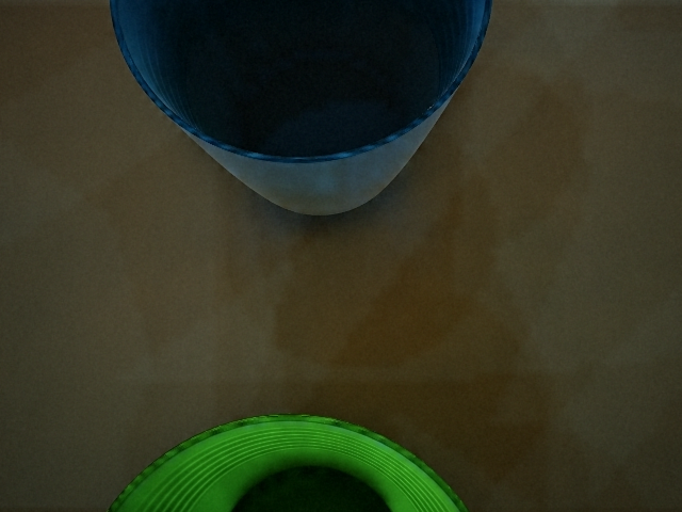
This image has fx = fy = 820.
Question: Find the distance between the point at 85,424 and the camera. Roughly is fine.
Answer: Close to 23 cm.

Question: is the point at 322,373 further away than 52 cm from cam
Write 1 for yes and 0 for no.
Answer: 0

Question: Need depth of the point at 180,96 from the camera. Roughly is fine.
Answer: I'd estimate 20 cm.

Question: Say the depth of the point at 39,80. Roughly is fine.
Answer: 25 cm.

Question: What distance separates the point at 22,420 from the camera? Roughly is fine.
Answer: 23 cm from the camera.

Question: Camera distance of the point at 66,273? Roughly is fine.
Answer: Close to 24 cm.

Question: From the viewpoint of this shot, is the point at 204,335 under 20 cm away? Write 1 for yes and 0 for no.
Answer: 0

